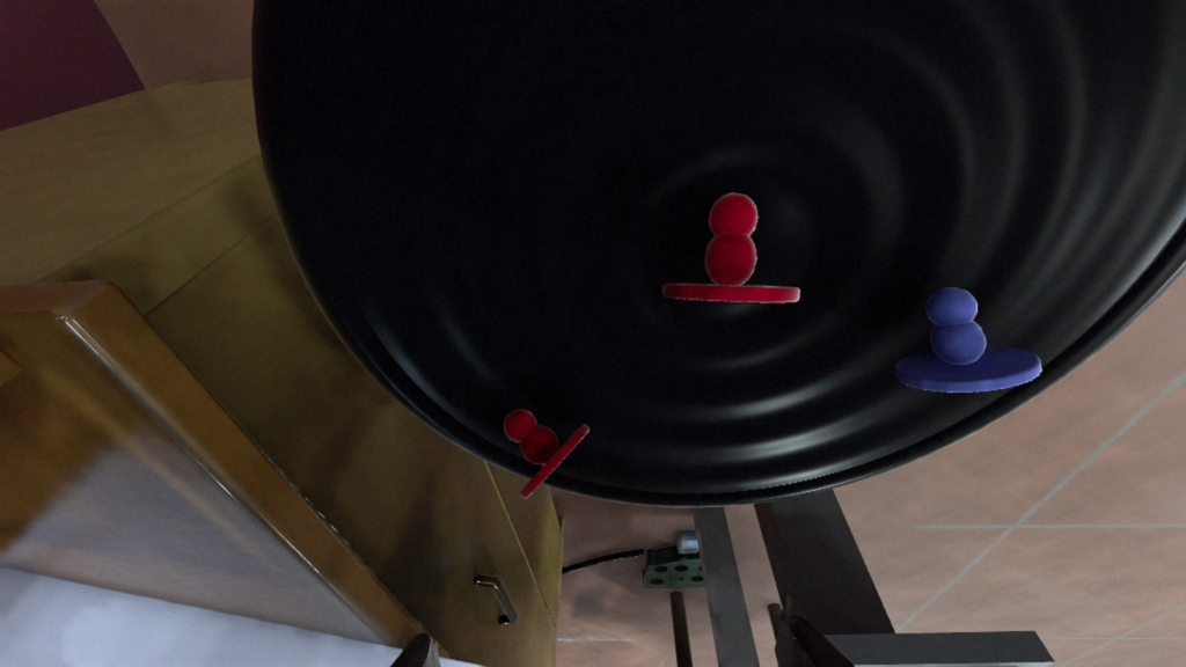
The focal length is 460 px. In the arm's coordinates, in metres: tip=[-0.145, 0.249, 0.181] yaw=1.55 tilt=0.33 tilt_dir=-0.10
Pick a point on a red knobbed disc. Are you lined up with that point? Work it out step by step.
Red knobbed disc: pixel (723, 268)
Where the gripper would land: (604, 295)
Error right in the picture ≈ 0.034 m
Error up in the picture ≈ 0.034 m
Picture right, in the arm's axes = (cos(yaw), sin(yaw)) = (cos(1.55), sin(1.55)) = (0.021, 1.000)
Picture up, in the arm's axes = (-sin(yaw), cos(yaw)) = (-1.000, 0.021)
Move = error right × picture right + error up × picture up = 0.034 × (0.021, 1.000) + 0.034 × (-1.000, 0.021) = (-0.033, 0.035) m
Target = tip + move = (-0.145, 0.249) + (-0.033, 0.035) = (-0.178, 0.284) m
Length of the move = √((-0.033)² + 0.035²) = 0.048 m
Lined up (within 0.02 m)? 0.048 ≥ 0.02, so no
